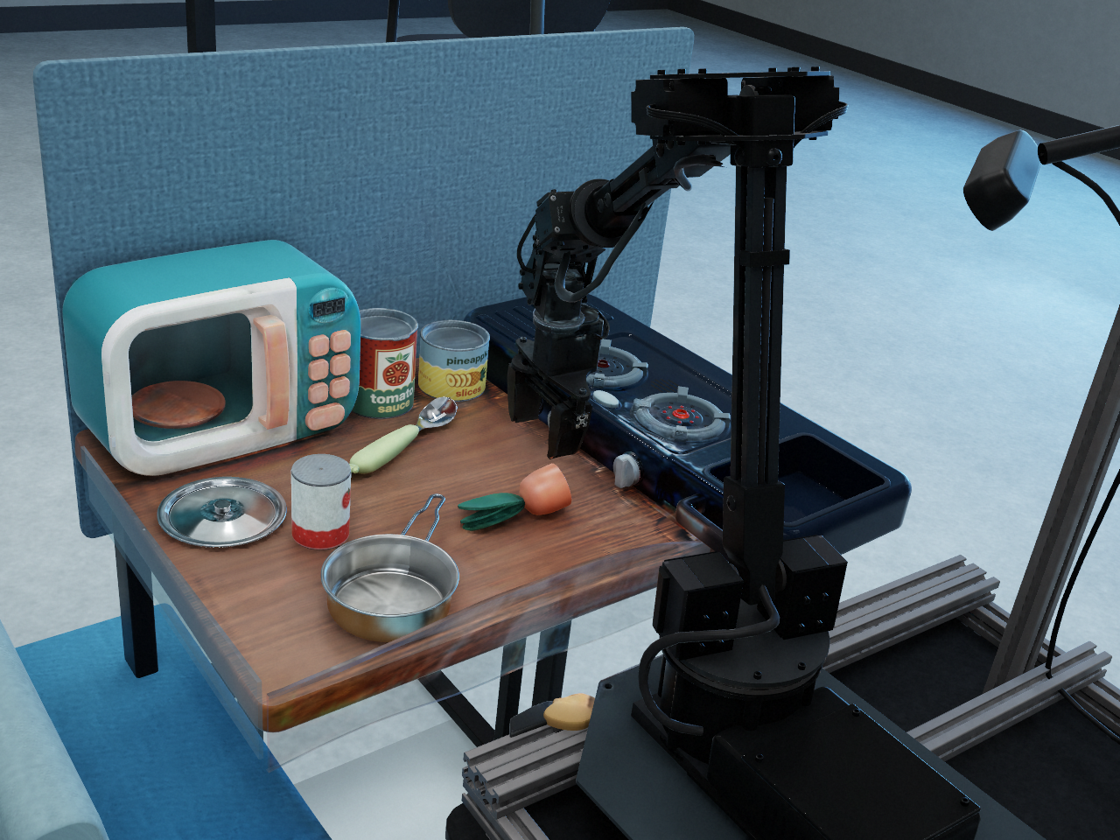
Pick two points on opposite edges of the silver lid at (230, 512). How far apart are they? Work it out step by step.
Physical size ≈ 9.9 cm
Edges: (156, 512), (286, 512)
Size in pixels = 286 − 156 = 130 px
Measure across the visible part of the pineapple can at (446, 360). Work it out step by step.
Physical size ≈ 6.5 cm
Edges: (419, 359), (487, 362)
Size in pixels = √((487 − 419)² + (362 − 359)²) = 68 px
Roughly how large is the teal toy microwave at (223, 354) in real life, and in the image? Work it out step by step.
Physical size ≈ 24.0 cm
Edges: (69, 381), (360, 332)
Size in pixels = √((360 − 69)² + (381 − 332)²) = 295 px
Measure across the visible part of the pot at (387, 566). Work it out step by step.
Physical size ≈ 9.7 cm
Edges: (331, 615), (445, 551)
Size in pixels = √((445 − 331)² + (615 − 551)²) = 131 px
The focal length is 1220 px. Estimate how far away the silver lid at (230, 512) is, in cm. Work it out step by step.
Distance = focal length × physical size ÷ size in pixels = 1220 × 9.9 ÷ 130 = 92.9 cm
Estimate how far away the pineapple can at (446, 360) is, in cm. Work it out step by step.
Distance = focal length × physical size ÷ size in pixels = 1220 × 6.5 ÷ 68 = 116.6 cm
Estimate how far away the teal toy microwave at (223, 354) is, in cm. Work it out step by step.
Distance = focal length × physical size ÷ size in pixels = 1220 × 24.0 ÷ 295 = 99.3 cm
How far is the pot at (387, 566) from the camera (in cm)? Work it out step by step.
Distance = focal length × physical size ÷ size in pixels = 1220 × 9.7 ÷ 131 = 90.3 cm
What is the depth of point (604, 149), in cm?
128.8
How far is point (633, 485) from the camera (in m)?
1.063
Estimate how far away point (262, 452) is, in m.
1.055
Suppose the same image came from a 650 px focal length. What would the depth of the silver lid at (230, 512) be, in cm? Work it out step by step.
Distance = focal length × physical size ÷ size in pixels = 650 × 9.9 ÷ 130 = 49.5 cm
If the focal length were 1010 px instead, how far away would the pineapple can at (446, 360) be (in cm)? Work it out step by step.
Distance = focal length × physical size ÷ size in pixels = 1010 × 6.5 ÷ 68 = 96.5 cm
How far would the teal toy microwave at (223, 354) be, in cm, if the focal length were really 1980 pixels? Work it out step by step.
Distance = focal length × physical size ÷ size in pixels = 1980 × 24.0 ÷ 295 = 161.1 cm
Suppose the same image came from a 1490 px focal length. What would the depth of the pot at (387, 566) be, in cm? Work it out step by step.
Distance = focal length × physical size ÷ size in pixels = 1490 × 9.7 ÷ 131 = 110.3 cm
